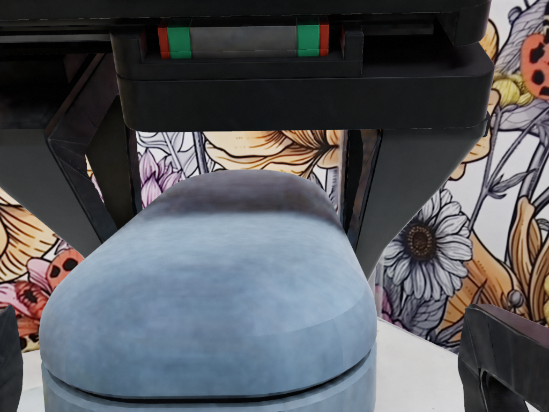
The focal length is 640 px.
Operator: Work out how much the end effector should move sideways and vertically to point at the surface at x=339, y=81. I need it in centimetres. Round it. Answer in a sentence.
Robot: The end effector points straight at the surface at x=339, y=81 after shifting 2 cm to the right and 5 cm up.
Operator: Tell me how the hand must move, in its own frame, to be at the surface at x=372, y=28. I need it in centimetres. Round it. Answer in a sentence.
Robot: In the tool frame, the surface at x=372, y=28 is offset from the fingertips by 2 cm to the right, 5 cm up and 2 cm forward.
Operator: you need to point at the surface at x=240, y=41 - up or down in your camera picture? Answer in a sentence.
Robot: For the fingers to point right at the surface at x=240, y=41, the wrist-cam view says move up.
